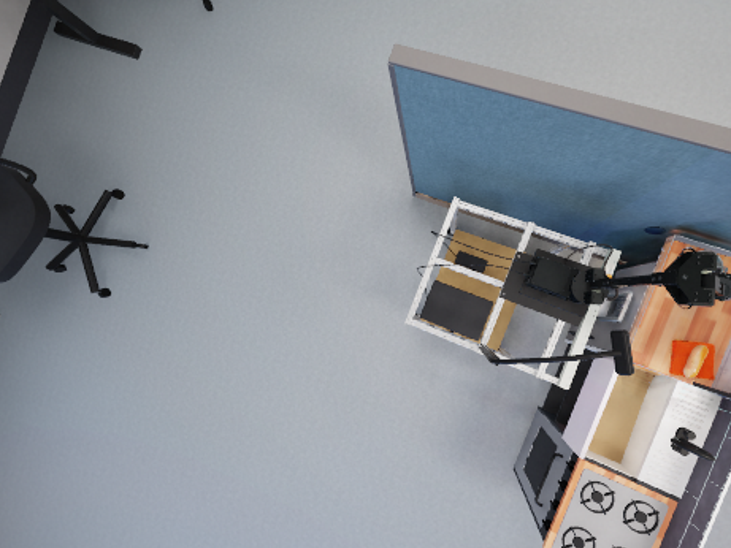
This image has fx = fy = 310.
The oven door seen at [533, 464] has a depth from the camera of 114 centimetres.
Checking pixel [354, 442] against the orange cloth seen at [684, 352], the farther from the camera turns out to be pixel [354, 442].
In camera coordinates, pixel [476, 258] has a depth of 134 centimetres.
